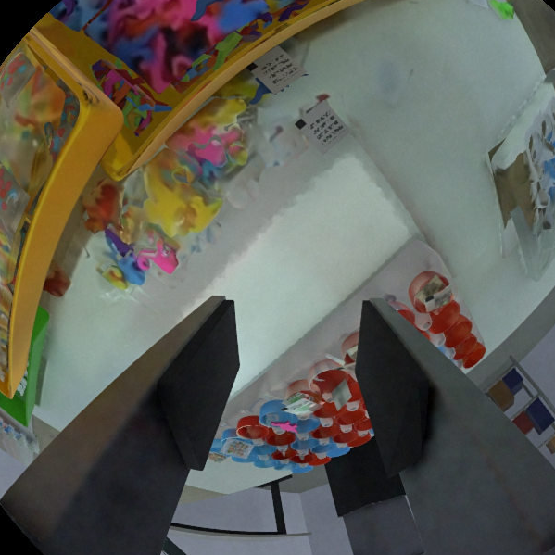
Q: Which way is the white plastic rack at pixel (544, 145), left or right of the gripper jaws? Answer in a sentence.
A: For the white plastic rack at pixel (544, 145), it's right.
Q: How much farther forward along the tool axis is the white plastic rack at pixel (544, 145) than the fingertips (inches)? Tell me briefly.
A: 3 in or so.
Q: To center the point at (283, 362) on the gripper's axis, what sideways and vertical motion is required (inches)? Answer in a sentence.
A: Correction is 0 in left and 3 in down.
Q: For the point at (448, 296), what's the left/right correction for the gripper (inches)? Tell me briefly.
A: Around 4 in right.
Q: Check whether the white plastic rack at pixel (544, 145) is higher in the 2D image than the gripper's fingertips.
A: Yep.
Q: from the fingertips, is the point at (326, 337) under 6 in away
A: yep
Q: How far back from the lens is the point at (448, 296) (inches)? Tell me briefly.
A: Approximately 6 in.
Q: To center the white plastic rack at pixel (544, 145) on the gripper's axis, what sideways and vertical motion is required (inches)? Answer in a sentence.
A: The sideways and vertical offset from the gripper's axis to the white plastic rack at pixel (544, 145) is 8 in right and 5 in up.
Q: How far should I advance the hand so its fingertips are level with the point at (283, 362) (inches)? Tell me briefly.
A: About 4 in.
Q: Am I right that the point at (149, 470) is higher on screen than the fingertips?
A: Nope.
